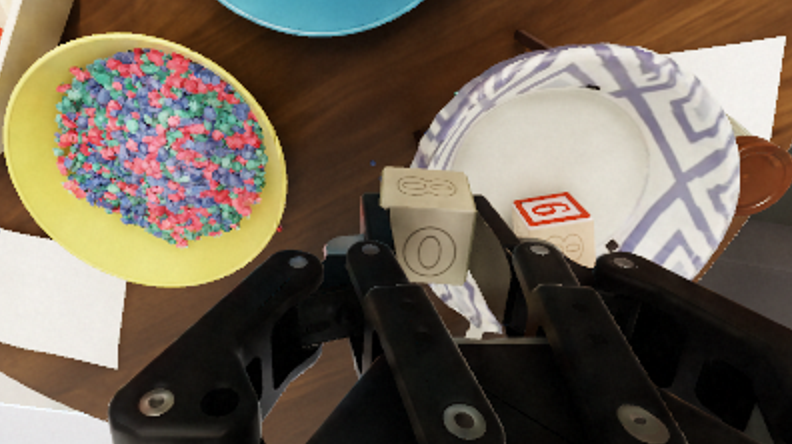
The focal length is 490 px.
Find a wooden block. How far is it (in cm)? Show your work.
Location: (433, 235)
Edges: (422, 281), (430, 170)
Size in the image = √((430 − 422)² + (281 − 170)²) = 111 px
Physical size ≈ 3.8 cm
Depth = focal length × physical size ÷ size in the image = 490 × 3.8 ÷ 111 = 16.8 cm
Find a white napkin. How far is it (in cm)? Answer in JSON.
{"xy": [33, 307], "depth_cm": 44.3}
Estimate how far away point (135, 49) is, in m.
0.296
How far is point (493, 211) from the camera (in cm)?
15.4
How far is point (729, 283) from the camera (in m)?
0.981
